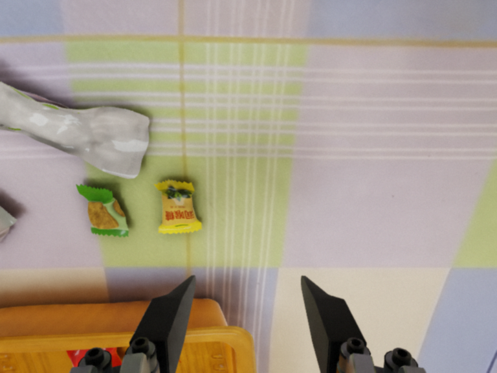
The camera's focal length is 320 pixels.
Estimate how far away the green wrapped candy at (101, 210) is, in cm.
23.0
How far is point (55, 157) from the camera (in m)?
0.22
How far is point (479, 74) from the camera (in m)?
0.20
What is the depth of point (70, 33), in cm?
18.5
